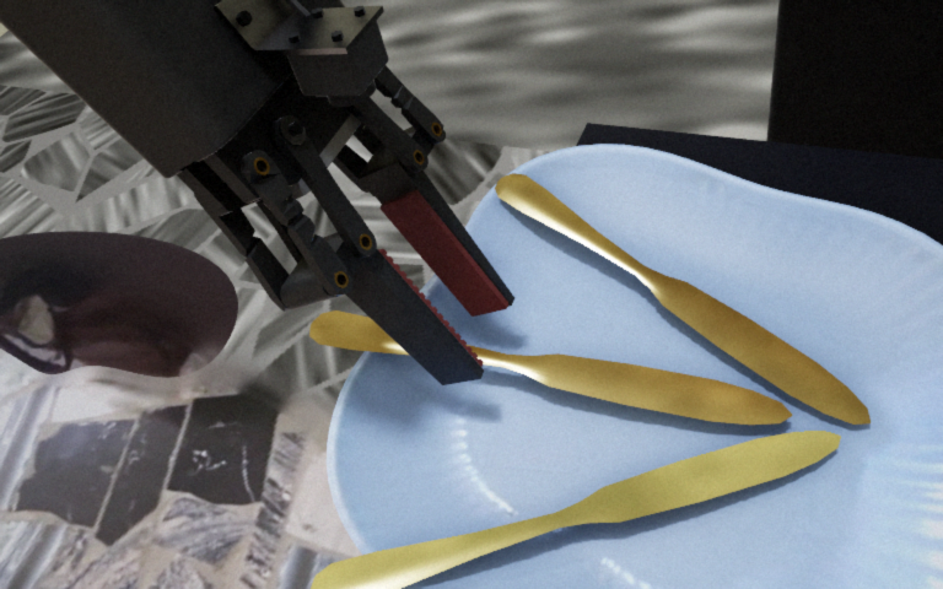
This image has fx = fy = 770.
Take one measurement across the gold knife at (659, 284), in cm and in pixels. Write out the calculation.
Physical span ≈ 21.0 cm
Opposite edges: (498, 180), (870, 422)
Span in the image = √((870 - 498)² + (422 - 180)²) = 444 px
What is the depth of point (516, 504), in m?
0.322
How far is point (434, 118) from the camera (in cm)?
32.2
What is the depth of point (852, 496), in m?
0.292
